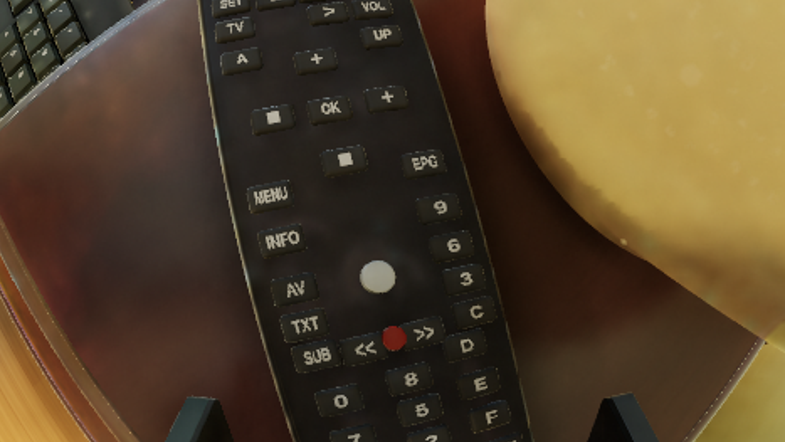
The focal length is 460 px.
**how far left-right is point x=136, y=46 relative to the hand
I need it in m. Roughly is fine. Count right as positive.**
-0.08

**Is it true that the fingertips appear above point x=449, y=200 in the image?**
Nope

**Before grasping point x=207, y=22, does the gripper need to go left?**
Yep

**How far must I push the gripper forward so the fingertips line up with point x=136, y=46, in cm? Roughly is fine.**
5

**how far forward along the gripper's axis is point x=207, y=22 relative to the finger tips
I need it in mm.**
32

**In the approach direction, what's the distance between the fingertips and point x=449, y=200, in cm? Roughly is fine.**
2

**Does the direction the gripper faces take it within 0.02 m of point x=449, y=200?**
Nope

